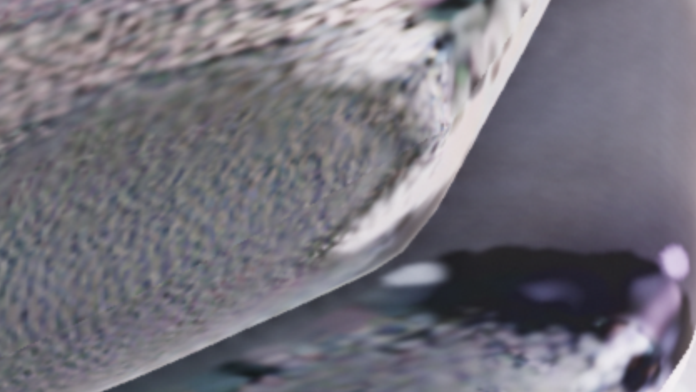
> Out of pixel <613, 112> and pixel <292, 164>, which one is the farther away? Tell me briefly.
pixel <613, 112>
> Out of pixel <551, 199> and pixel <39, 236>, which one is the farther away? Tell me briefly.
pixel <551, 199>
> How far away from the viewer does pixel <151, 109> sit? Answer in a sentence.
Pixel <151, 109> sits about 60.9 centimeters away.
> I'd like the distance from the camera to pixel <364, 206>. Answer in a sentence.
Pixel <364, 206> sits about 62.4 centimeters away.
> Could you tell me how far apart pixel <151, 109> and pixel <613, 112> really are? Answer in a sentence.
It's about 12.8 centimeters.
